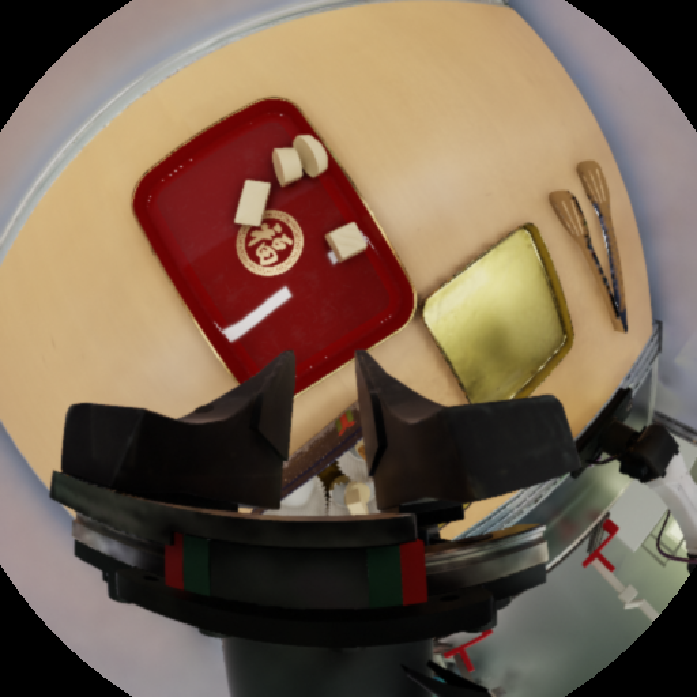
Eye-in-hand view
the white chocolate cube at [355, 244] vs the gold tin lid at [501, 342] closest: white chocolate cube
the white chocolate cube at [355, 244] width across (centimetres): 3
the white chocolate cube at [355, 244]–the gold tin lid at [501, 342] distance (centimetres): 19
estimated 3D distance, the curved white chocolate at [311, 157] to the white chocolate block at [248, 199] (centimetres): 6
